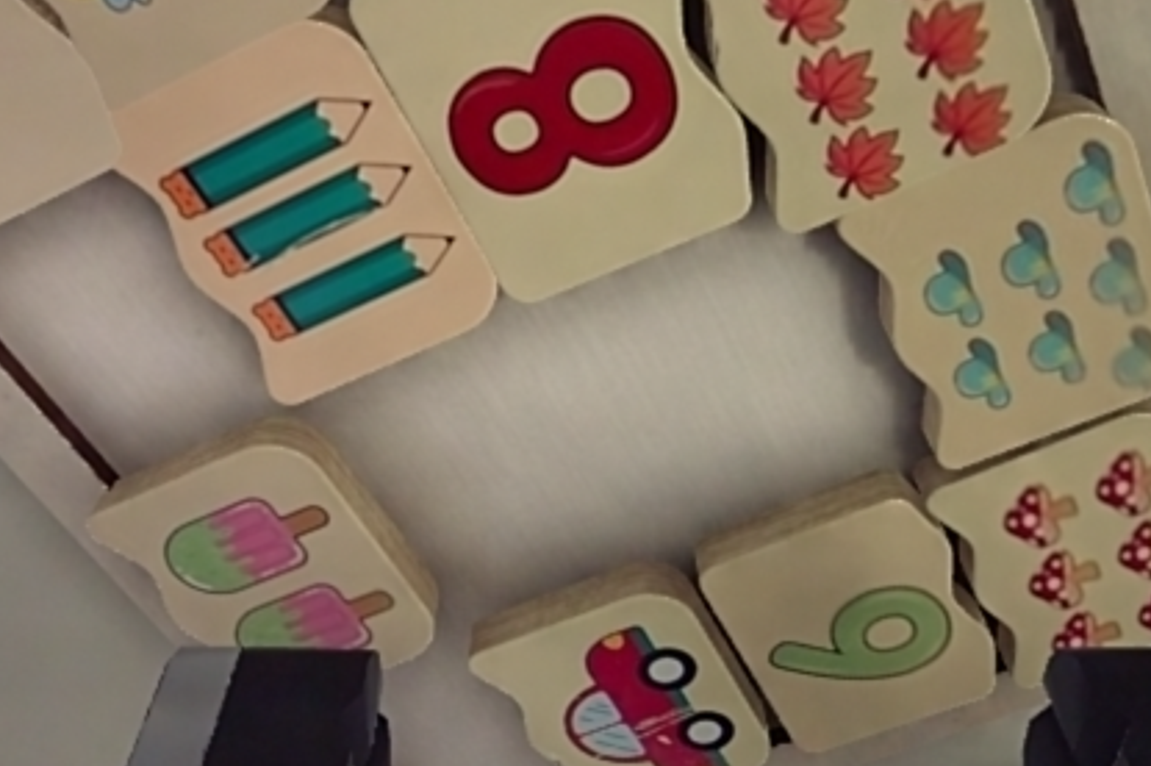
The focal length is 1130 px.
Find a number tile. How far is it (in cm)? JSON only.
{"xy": [786, 586], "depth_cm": 13.2}
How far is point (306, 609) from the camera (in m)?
0.133
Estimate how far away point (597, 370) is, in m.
0.125
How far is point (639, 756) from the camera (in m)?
0.145
